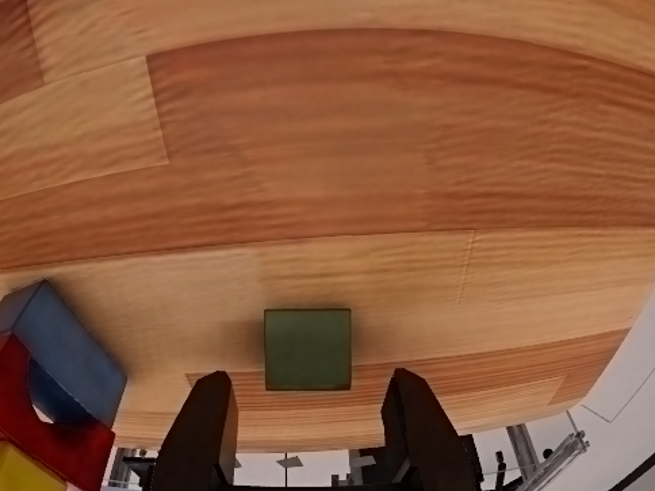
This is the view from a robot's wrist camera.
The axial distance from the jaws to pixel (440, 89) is 20 mm.
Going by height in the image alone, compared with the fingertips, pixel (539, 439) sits lower.
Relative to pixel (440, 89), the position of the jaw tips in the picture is lower.
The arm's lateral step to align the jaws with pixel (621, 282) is 135 mm right.
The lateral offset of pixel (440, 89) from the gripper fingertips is 31 mm right.
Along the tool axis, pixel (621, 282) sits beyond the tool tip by 19 mm.
